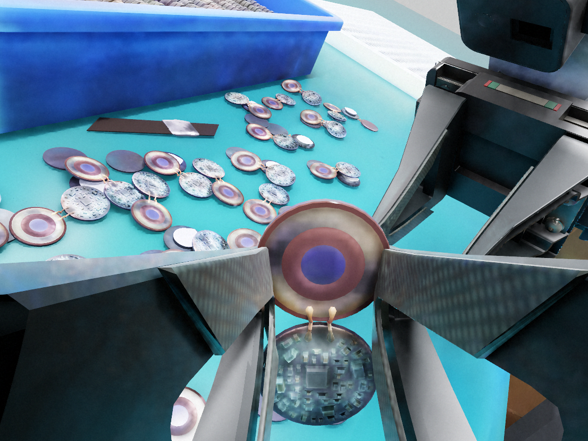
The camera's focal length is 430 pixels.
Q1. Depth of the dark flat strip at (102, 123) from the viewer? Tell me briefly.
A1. It's 306 millimeters away.

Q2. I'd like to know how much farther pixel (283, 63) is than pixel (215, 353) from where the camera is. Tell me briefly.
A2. Pixel (283, 63) is 468 millimeters farther back.

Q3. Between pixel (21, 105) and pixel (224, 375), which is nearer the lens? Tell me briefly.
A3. Pixel (224, 375) is nearer the lens.

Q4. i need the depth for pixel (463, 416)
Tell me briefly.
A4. Somewhere near 64 millimeters.

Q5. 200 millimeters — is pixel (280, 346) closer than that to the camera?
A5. yes

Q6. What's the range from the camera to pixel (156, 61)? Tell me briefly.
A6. Estimated at 328 millimeters.

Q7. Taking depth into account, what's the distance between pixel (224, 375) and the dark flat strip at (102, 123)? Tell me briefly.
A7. Best guess: 284 millimeters.

